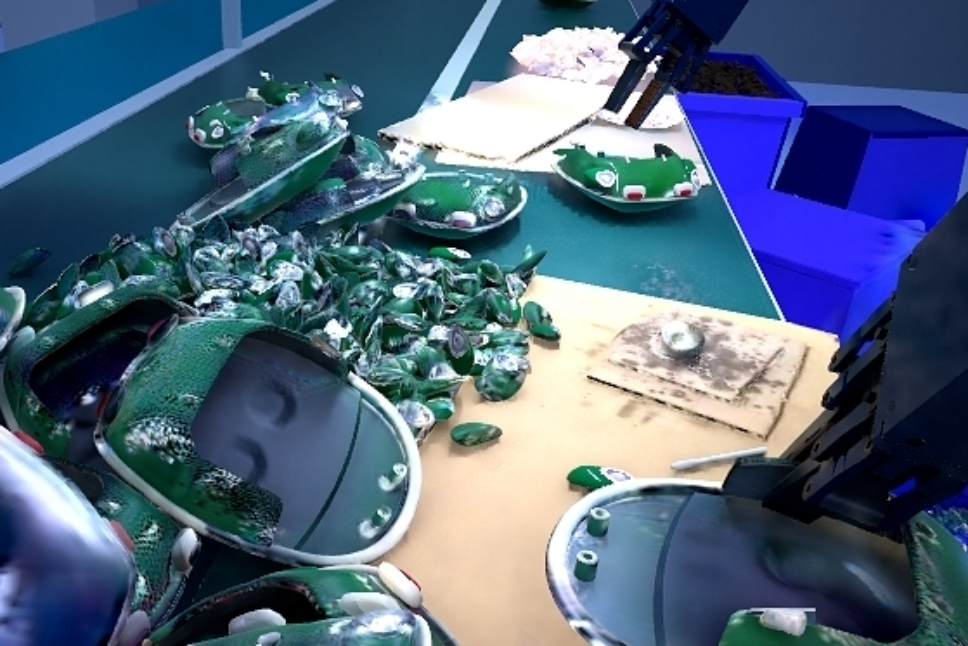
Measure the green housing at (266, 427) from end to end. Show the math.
True span ≈ 18.0 cm
Endpoints: (121, 379), (422, 479)
Span in pixels = √((422 − 121)² + (479 − 379)²) = 317 px
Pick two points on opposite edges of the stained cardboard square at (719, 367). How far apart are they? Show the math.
True span ≈ 13.2 cm
Endpoints: (619, 333), (786, 390)
Span in pixels = √((786 − 619)² + (390 − 333)²) = 176 px
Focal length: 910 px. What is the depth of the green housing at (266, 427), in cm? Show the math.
Distance from the camera = focal length × true span ÷ span in pixels = 910 × 18.0 ÷ 317 = 51.7 cm
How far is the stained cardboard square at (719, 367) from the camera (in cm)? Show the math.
Distance from the camera = focal length × true span ÷ span in pixels = 910 × 13.2 ÷ 176 = 68.2 cm
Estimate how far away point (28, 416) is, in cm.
53.2
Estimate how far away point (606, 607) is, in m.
0.362
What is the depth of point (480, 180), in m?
1.020
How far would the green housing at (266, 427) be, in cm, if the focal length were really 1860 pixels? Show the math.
Distance from the camera = focal length × true span ÷ span in pixels = 1860 × 18.0 ÷ 317 = 105.6 cm
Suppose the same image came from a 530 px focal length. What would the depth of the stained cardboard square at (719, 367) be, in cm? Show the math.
Distance from the camera = focal length × true span ÷ span in pixels = 530 × 13.2 ÷ 176 = 39.8 cm
